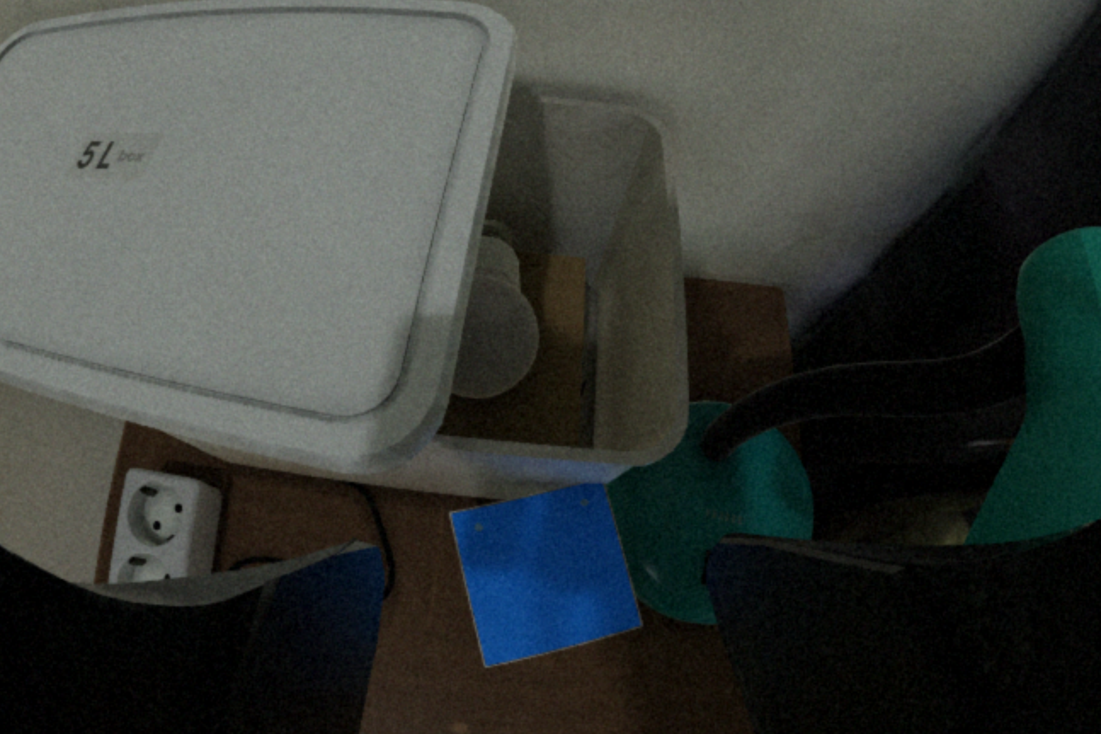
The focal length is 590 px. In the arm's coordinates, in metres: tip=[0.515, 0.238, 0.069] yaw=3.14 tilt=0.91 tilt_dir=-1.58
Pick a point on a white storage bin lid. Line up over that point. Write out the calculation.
White storage bin lid: at (171, 155)
Spot straight below the gripper: (515, 565)
Error right in the picture: about -0.112 m
Error up in the picture: about 0.110 m
Picture right, in the arm's axes = (cos(yaw), sin(yaw)) = (cos(3.14), sin(3.14)) = (-1.000, 0.002)
Picture up, in the arm's axes = (-sin(yaw), cos(yaw)) = (-0.002, -1.000)
Move = error right * picture right + error up * picture up = -0.112 * (-1.000, 0.002) + 0.110 * (-0.002, -1.000) = (0.112, -0.110) m
Goal = tip + move = (0.515, 0.238) + (0.112, -0.110) = (0.627, 0.128) m
Length of the move = sqrt(0.112^2 + (-0.110)^2) = 0.157 m
Lined up before moving (within 0.02 m)? 0.157 >= 0.02, so no
